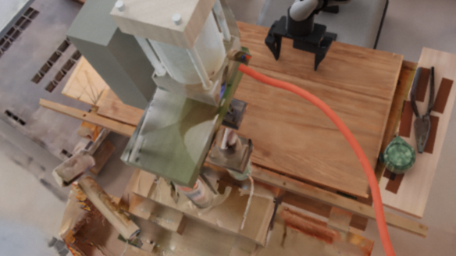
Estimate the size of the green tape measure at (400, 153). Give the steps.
Physical size ≈ 6.1 cm
Edge pixels: (388, 169), (408, 144)
Size in the image = √((408 - 388)² + (169 - 144)²) = 32 px
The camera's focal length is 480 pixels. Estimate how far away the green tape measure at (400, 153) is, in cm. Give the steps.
Depth = focal length × physical size / size in the image = 480 × 6.1 / 32 = 91.5 cm
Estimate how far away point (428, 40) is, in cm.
196.3
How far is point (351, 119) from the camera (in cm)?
100.8
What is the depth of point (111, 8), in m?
0.724
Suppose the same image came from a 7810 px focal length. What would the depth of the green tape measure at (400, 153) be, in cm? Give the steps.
Depth = focal length × physical size / size in the image = 7810 × 6.1 / 32 = 1488.8 cm
